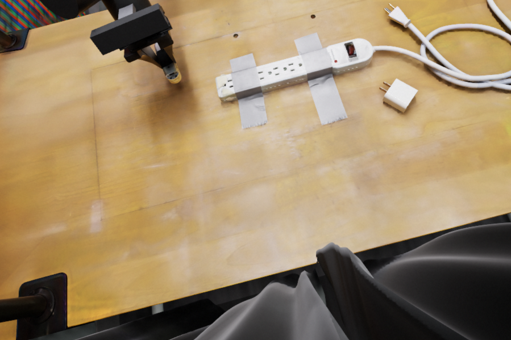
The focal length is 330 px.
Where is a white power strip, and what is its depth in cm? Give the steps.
Location: (279, 75)
Opposite edges: (259, 79), (305, 67)
Size in pixels = √((305 - 259)² + (79 - 67)²) = 48 px
Real size ≈ 8.5 cm
Distance from the camera = focal length × real size / size in pixels = 330 × 8.5 / 48 = 58.4 cm
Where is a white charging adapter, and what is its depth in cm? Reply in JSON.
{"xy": [403, 97], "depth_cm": 55.9}
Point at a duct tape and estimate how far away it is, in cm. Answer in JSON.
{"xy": [243, 66], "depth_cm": 63.8}
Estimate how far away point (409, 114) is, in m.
0.578
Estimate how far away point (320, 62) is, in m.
0.594
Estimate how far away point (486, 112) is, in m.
0.567
